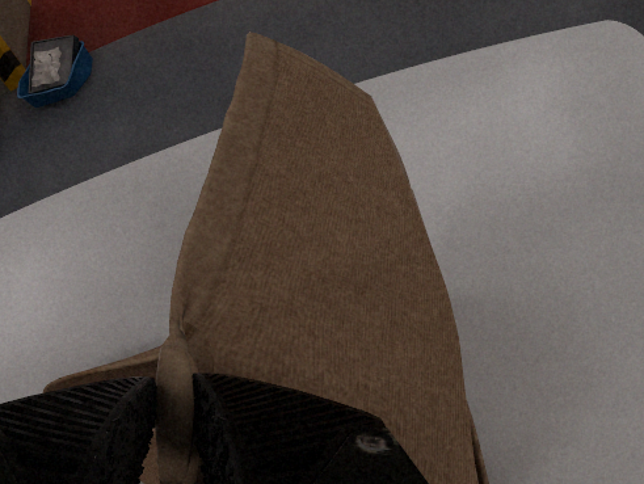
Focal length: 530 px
how far between the grey tray at column 66, row 75 and the spot at column 350, row 200
Measure in cm. Use a full sentence. -> Between the grey tray at column 66, row 75 and the spot at column 350, row 200, the distance is 192.5 cm.
What's the distance from my viewpoint to the grey tray at column 66, row 75, in cm? Use a full sentence. -> The camera is separated from the grey tray at column 66, row 75 by 176.0 cm.
Depth to the spot at column 350, row 200, please. Measure in cm. Use a full sentence. -> The spot at column 350, row 200 lies at roughly 21.3 cm from the camera.
Check: the spot at column 120, row 249 nearer than 20 cm to camera? Reply YES or NO. -> NO.
What is the distance between the camera and the spot at column 407, row 217, in cm? Use a full sentence. -> The spot at column 407, row 217 appears at a camera distance of 23.4 cm.
So how far away from us is the spot at column 339, row 93 in this picture, in cm? Use a full sentence. -> The spot at column 339, row 93 is at a depth of 25.7 cm.
Need the closer of the spot at column 12, row 295 and the spot at column 260, row 306 to the camera. Use a full sentence. -> Between the spot at column 12, row 295 and the spot at column 260, row 306, the one more in the foreground is the spot at column 260, row 306.
Along the viewing direction, how far away is the spot at column 500, row 109, in cm? Use a full sentence. -> The camera sees the spot at column 500, row 109 at a depth of 47.5 cm.
